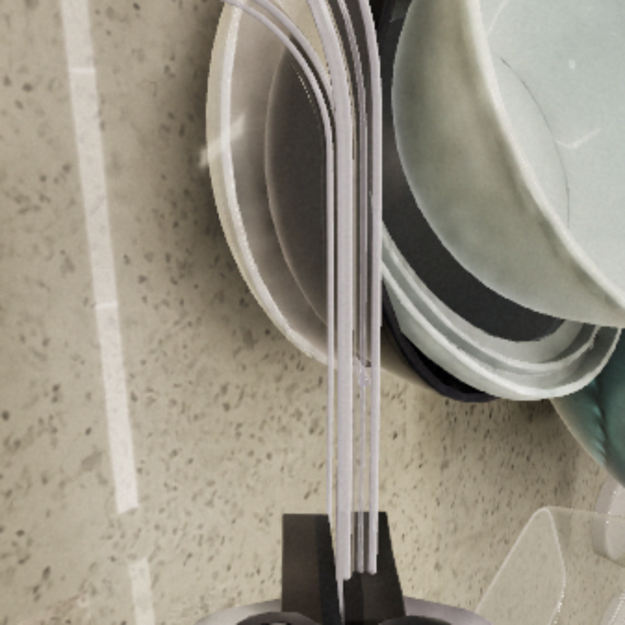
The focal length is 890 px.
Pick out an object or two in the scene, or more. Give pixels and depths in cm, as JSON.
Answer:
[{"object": "light blue bowl", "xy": [583, 10], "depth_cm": 32.5}]

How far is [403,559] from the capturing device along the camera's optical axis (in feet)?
1.408

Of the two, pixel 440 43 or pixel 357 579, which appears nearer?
pixel 357 579

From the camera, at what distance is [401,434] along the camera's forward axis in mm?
413

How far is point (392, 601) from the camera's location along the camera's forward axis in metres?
0.106

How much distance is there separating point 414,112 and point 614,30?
11.9 cm

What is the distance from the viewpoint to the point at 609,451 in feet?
1.470

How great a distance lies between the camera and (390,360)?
27.6 cm

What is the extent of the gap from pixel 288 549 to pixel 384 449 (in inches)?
11.30

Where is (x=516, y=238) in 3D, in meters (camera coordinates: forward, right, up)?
(0.237, 0.054, 0.019)

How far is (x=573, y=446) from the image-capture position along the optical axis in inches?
22.57

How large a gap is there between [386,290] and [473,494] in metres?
0.255

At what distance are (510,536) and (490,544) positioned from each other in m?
0.025

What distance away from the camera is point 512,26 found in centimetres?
32.4

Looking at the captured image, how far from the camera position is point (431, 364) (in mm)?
327

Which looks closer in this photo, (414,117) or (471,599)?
(414,117)

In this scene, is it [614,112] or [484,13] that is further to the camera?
[614,112]

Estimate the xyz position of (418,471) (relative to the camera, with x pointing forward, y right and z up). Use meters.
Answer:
(0.429, 0.052, -0.078)
